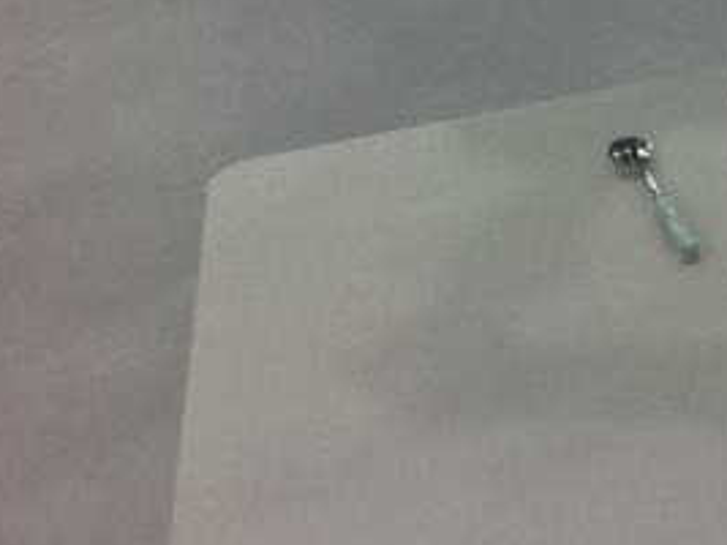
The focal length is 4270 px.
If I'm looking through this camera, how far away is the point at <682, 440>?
Close to 2.37 m.

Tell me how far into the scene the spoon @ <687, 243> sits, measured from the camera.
Depth: 2.54 m.

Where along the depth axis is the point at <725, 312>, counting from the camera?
2.48 m.

